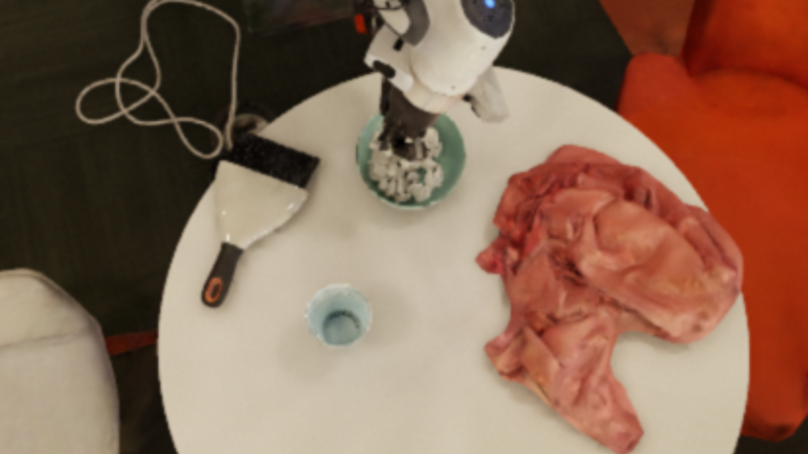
narrower than 20 centimeters, the blue cup? Answer yes or no.

yes

